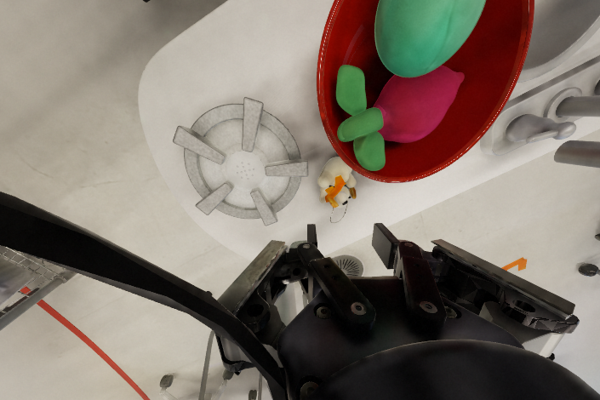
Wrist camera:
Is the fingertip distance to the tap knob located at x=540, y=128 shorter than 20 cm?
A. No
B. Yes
A
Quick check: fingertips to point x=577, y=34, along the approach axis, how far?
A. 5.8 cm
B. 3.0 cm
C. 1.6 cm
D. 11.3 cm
D
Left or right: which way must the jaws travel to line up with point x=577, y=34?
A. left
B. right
B
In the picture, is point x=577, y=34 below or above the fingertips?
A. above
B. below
A
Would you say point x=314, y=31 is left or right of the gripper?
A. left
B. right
A
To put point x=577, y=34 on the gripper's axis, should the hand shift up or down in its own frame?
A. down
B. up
B
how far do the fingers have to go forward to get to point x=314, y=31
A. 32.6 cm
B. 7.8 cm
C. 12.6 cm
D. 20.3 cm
B
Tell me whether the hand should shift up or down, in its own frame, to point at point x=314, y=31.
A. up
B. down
A
